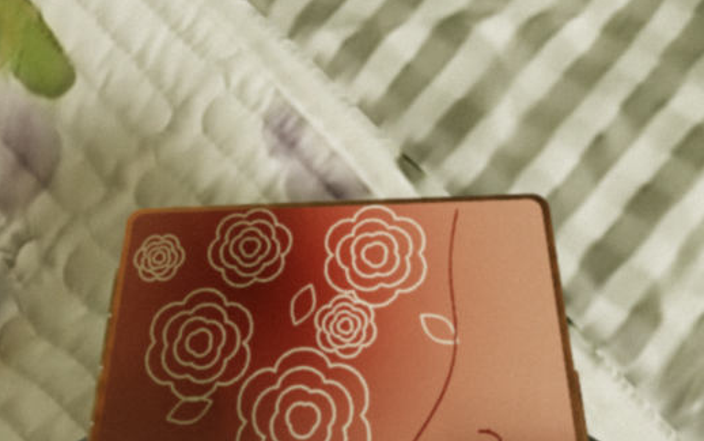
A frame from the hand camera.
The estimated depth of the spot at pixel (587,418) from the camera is 16.8 cm.
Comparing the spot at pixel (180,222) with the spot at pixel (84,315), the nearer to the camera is the spot at pixel (180,222).
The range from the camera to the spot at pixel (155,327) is 9.4 cm.
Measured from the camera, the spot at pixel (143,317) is 9.5 cm away.
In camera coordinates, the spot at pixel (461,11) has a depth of 18.3 cm.
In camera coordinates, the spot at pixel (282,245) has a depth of 9.9 cm.
